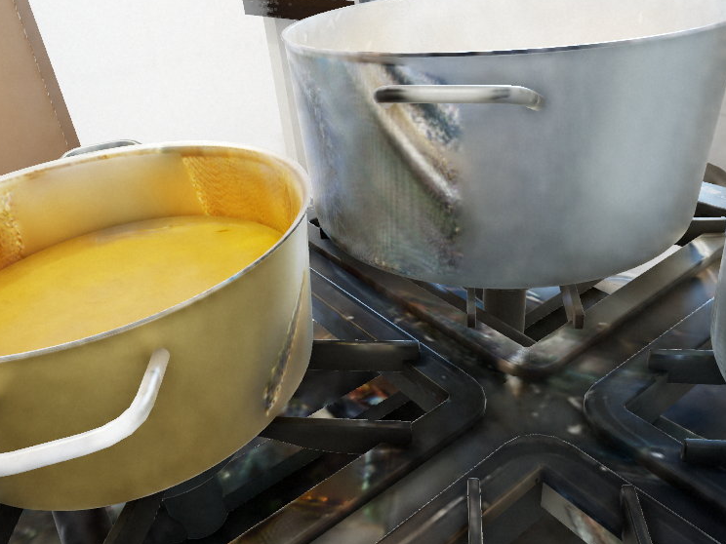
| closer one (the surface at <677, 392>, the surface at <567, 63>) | the surface at <567, 63> |
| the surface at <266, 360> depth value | 31 cm |
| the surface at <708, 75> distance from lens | 38 cm |
